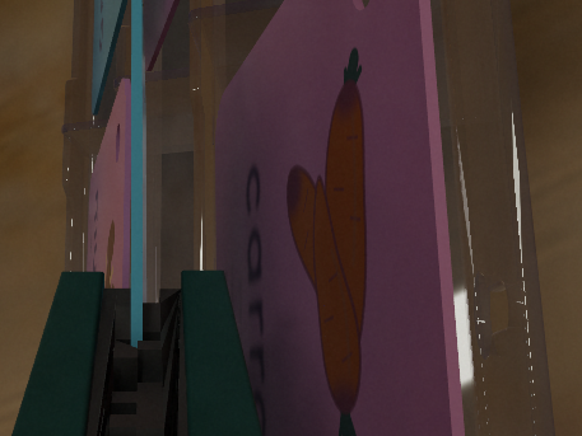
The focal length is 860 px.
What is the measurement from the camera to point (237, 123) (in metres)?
0.134

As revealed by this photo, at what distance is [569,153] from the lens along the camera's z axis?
0.191 metres

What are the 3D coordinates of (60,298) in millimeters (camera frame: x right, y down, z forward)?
(-21, 7, 76)

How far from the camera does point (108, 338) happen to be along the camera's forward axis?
73 mm

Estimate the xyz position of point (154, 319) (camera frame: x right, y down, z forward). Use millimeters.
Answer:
(-12, 9, 76)

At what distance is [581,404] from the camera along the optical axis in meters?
0.182

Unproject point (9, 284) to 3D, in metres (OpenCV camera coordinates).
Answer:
(-0.072, 0.017, 0.214)

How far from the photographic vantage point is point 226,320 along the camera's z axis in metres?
0.075

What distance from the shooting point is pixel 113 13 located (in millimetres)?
158

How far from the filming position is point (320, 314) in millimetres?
95

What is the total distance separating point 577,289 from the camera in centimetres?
18.6

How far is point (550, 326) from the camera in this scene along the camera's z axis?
0.185m
